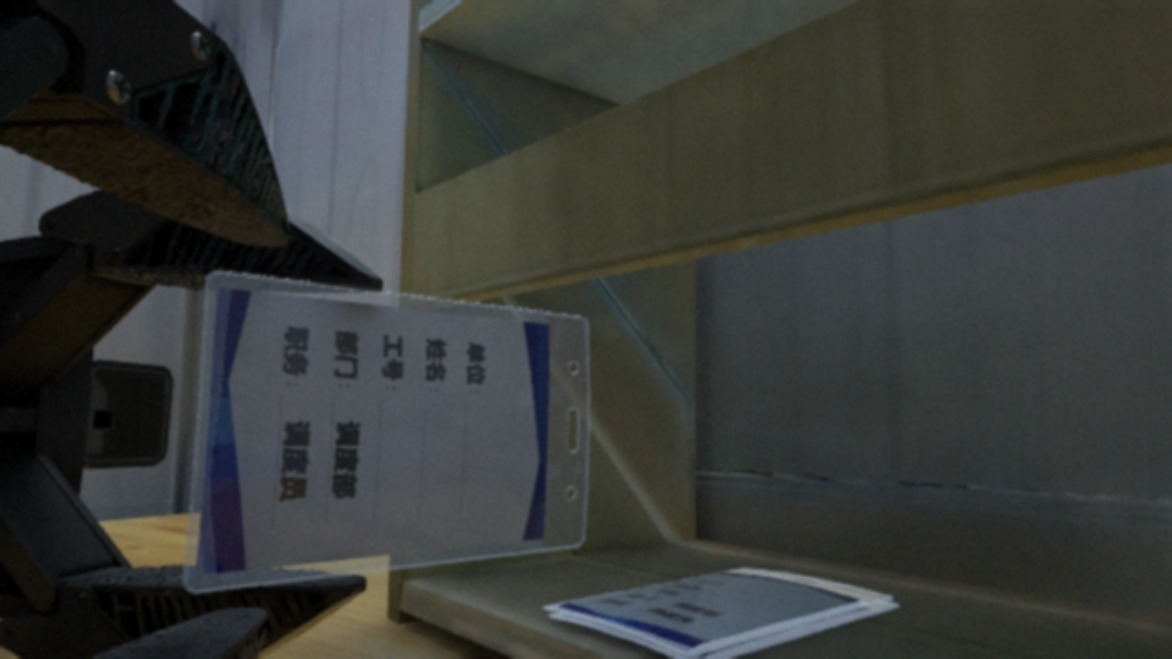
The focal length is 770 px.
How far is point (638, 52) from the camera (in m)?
0.391
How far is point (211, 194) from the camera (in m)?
0.150
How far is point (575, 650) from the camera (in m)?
0.250
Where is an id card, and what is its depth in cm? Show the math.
Pixel: (488, 471)
Edges: (383, 571), (404, 293)
Span in pixels = sqrt((404 - 383)^2 + (571 - 293)^2) = 279 px
Physical span ≈ 7.5 cm
Depth = focal length * physical span / span in pixels = 770 * 7.5 / 279 = 20.7 cm
